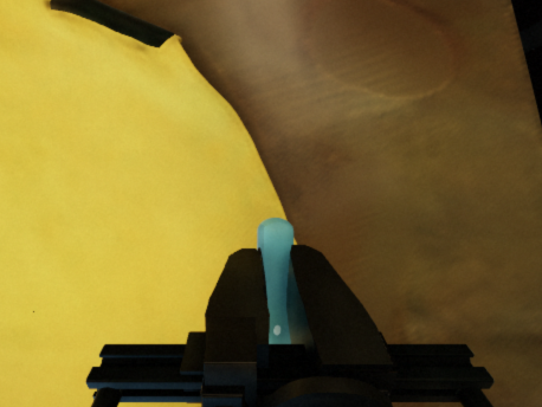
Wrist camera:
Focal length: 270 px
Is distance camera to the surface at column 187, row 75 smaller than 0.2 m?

yes

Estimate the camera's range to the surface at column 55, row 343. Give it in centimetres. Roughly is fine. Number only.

13

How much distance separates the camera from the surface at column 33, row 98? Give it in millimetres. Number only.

127

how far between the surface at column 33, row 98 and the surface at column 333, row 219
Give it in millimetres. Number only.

169

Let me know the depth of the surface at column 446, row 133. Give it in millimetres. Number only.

163

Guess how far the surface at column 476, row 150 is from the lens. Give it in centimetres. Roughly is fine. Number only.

17

